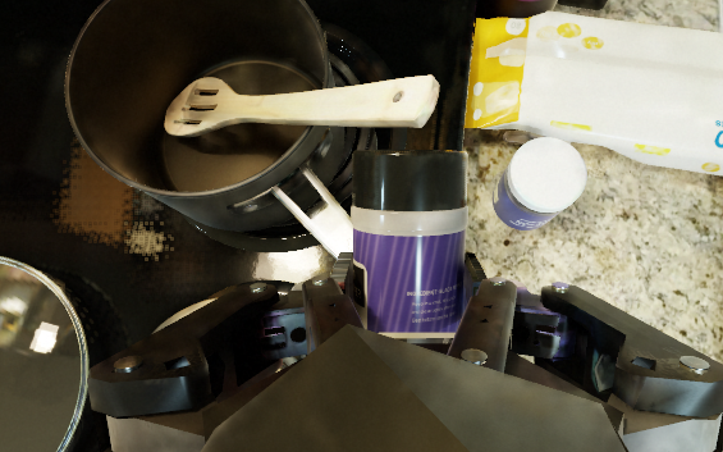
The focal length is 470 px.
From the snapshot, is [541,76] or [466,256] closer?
[466,256]

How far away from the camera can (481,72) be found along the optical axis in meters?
0.467

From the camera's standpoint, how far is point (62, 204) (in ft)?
1.459

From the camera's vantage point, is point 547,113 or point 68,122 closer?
point 547,113

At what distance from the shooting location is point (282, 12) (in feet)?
1.202

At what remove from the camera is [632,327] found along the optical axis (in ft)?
0.372

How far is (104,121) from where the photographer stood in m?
0.359

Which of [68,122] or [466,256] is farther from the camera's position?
[68,122]

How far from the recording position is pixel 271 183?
322 millimetres

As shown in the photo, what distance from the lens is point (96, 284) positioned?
42.4 centimetres

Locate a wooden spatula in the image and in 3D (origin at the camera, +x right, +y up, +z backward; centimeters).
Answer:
[389, 108], at (1.6, 6.1, -24.3)

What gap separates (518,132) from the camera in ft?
1.548

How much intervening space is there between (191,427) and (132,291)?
360 mm

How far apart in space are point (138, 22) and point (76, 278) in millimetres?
221

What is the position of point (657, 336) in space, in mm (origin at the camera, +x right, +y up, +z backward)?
(73, -27, -108)

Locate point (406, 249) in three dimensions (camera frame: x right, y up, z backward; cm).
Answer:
(1.6, -0.8, -16.1)

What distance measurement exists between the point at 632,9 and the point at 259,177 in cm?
47.4

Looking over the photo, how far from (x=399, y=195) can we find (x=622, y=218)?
387mm
